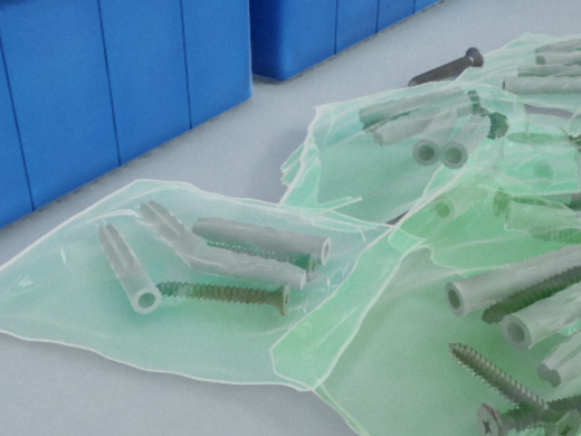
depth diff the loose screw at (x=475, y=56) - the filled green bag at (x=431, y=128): 9.2 centimeters.
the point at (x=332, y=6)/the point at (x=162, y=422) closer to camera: The point at (x=162, y=422).
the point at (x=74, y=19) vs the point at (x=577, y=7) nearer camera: The point at (x=74, y=19).
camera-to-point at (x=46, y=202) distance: 18.0 centimeters.
